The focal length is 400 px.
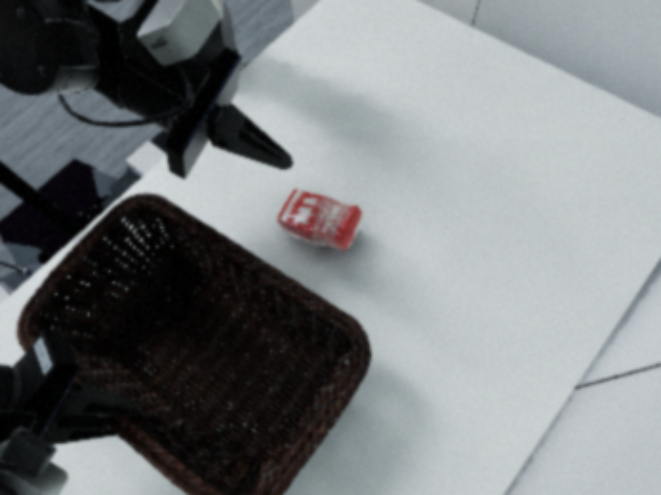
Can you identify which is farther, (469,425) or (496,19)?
(496,19)

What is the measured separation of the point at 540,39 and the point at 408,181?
11.38 inches

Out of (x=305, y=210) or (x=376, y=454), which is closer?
(x=376, y=454)

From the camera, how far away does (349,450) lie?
0.37 metres

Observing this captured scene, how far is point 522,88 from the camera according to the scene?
59.2cm

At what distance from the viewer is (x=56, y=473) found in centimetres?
20.1

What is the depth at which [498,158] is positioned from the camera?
537 millimetres

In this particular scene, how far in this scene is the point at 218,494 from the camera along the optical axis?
27.3 cm

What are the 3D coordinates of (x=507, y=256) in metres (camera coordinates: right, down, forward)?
(0.207, 0.019, 0.470)

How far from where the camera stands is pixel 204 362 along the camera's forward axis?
41.2 cm

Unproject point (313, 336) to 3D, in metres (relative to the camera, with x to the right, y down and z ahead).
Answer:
(-0.018, 0.096, 0.390)

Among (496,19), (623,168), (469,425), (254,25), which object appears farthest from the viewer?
(254,25)

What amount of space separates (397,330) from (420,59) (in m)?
0.41

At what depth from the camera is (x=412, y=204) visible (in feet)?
1.68

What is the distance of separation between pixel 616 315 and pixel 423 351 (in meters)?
0.21

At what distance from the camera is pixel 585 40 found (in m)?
0.58

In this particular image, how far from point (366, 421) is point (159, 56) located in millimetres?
358
